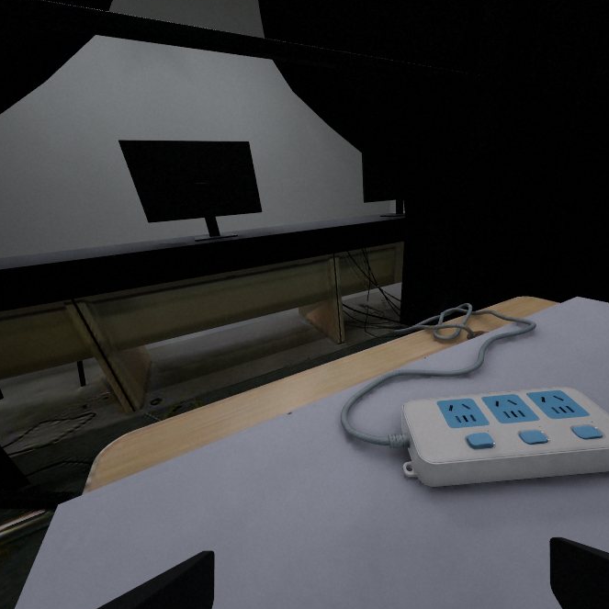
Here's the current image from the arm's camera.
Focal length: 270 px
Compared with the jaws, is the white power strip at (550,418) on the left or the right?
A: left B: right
B
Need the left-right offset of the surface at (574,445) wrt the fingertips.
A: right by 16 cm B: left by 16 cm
A
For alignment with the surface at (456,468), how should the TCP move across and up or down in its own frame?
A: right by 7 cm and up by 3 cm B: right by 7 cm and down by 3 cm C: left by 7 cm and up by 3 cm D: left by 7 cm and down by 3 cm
B
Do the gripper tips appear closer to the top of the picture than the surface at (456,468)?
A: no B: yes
A
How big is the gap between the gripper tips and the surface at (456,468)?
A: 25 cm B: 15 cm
B
